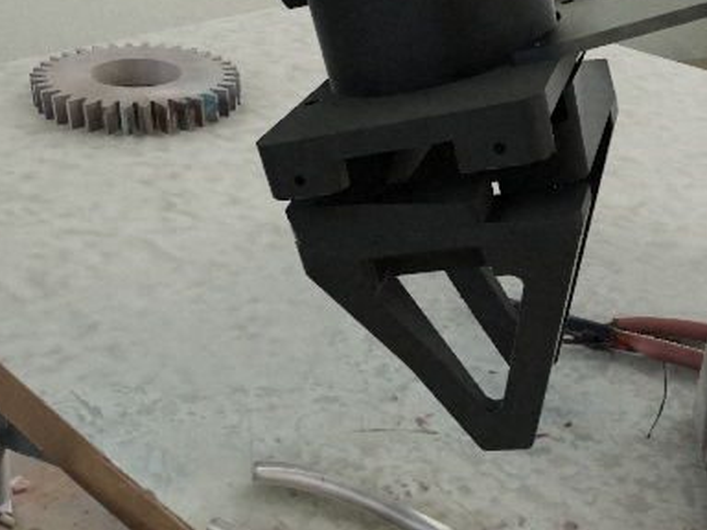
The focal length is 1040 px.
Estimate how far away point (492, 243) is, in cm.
22.8
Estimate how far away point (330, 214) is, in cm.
23.9
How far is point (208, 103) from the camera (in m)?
0.667
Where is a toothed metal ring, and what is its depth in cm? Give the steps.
Location: (210, 91)
Endpoints: (31, 89), (241, 89)
Apparent size = 241 - 31 = 210 px
True size ≈ 13.4 cm
Depth = focal length · true size / apparent size = 1040 · 13.4 / 210 = 66.4 cm
